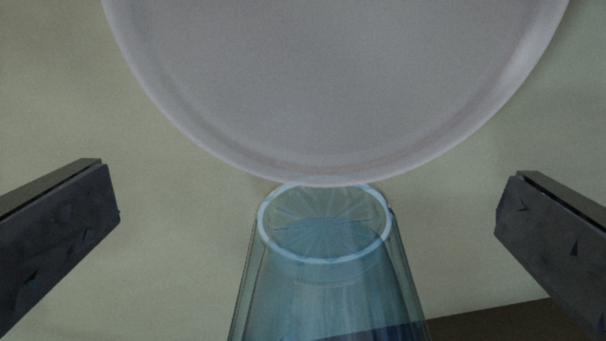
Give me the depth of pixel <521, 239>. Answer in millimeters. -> 63 mm
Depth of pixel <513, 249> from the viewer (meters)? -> 0.065 m
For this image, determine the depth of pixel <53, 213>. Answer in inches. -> 2.1 in
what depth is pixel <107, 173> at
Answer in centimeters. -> 6.9 cm
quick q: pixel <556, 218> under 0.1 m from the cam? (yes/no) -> yes
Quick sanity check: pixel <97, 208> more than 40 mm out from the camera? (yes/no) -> yes
